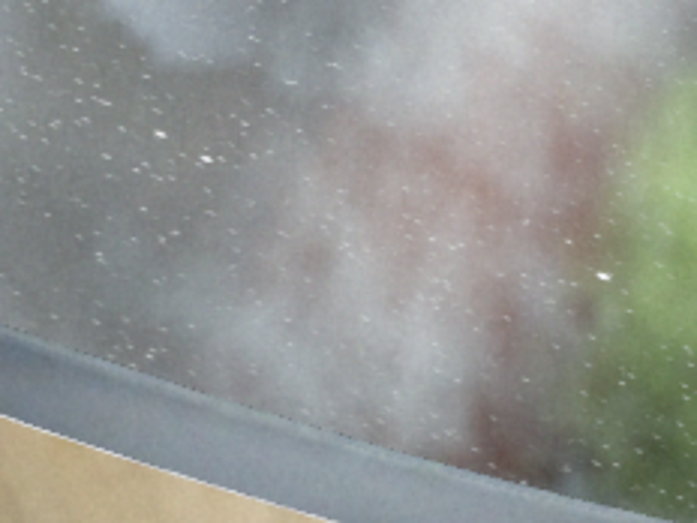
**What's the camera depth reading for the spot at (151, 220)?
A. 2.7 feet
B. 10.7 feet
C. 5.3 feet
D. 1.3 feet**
C.

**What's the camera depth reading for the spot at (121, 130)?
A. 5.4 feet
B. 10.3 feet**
A.

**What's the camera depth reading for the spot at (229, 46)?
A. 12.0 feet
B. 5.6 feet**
B.

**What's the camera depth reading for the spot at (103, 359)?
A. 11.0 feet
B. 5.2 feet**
B.

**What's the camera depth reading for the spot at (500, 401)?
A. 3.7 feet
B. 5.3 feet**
B.

